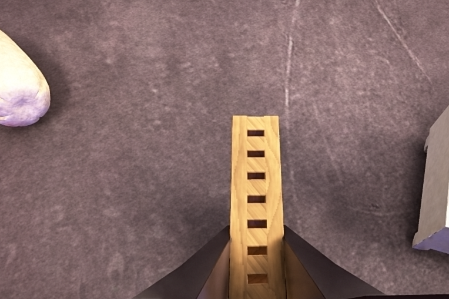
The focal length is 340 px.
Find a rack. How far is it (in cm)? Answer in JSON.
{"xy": [258, 140], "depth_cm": 14.1}
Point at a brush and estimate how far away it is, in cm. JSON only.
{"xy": [15, 95], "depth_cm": 23.9}
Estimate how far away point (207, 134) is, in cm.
28.4
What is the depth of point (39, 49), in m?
0.318
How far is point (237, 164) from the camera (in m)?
0.136
